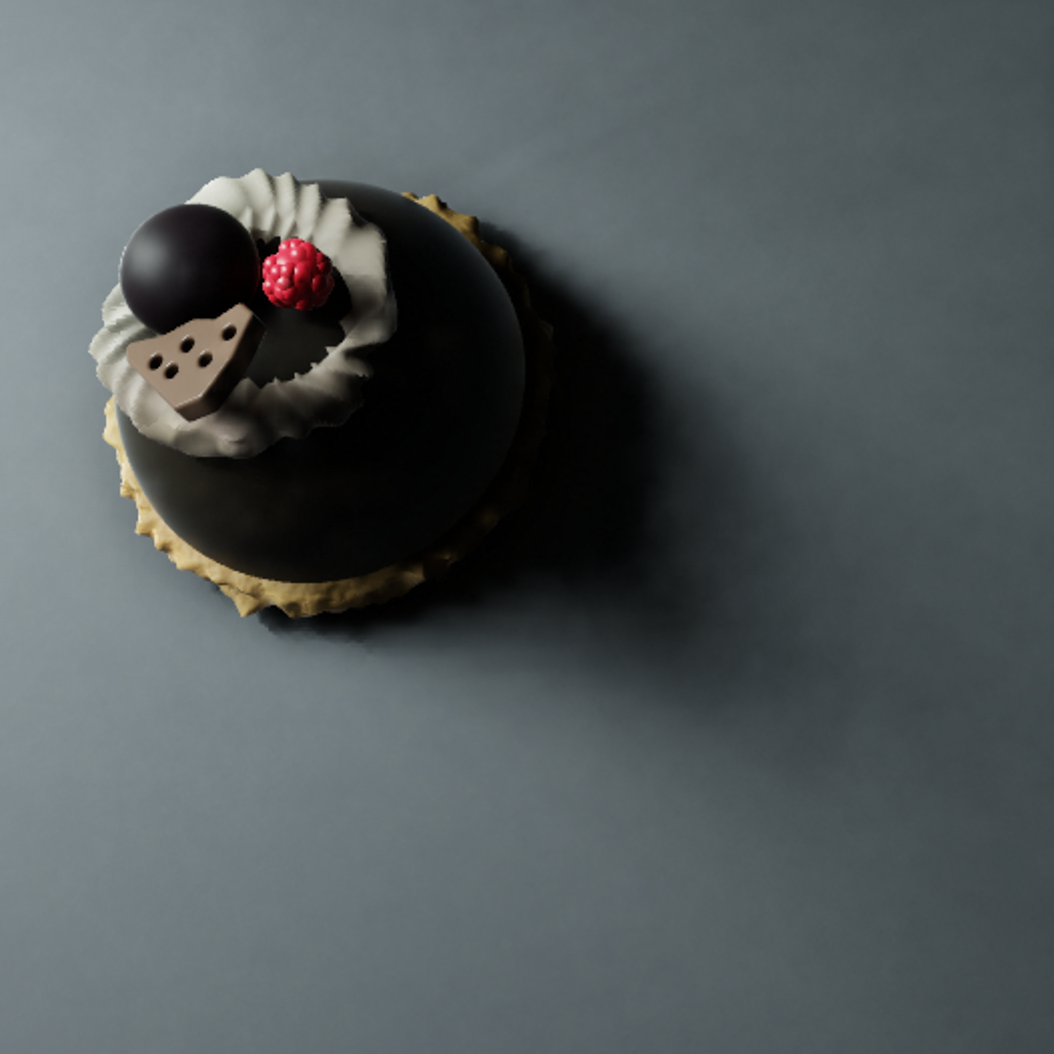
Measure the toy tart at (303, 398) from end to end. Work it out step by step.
Physical span: about 6.3 cm
Edges: (98, 373), (546, 429)
Apparent span = sqrt((546 - 98)^2 + (429 - 373)^2) = 451 px
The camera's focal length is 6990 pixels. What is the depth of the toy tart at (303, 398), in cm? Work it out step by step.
Distance from the camera = focal length * physical span / apparent span = 6990 * 6.3 / 451 = 97.6 cm
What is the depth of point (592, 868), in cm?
94.6
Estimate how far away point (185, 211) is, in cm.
95.5
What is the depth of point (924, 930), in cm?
92.9
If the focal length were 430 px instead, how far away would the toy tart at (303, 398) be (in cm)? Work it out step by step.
Distance from the camera = focal length * physical span / apparent span = 430 * 6.3 / 451 = 6.0 cm
